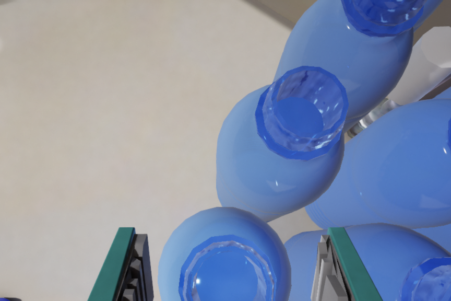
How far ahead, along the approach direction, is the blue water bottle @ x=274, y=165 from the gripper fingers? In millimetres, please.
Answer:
To be level with the blue water bottle @ x=274, y=165, the gripper must still advance 50 mm.
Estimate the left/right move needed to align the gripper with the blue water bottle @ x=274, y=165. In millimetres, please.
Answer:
Lining my fingers up with the blue water bottle @ x=274, y=165 takes a sideways move of 18 mm right.
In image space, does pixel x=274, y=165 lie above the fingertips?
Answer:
Yes.
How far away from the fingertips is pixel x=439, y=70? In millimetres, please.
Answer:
The straight-line distance between the gripper tips and pixel x=439, y=70 is 147 mm.
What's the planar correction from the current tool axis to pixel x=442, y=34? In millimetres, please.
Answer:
To center pixel x=442, y=34 on the tool axis, the gripper moves 105 mm right and 36 mm up.
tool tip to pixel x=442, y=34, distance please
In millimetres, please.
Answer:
The distance from the fingertips to pixel x=442, y=34 is 159 mm.
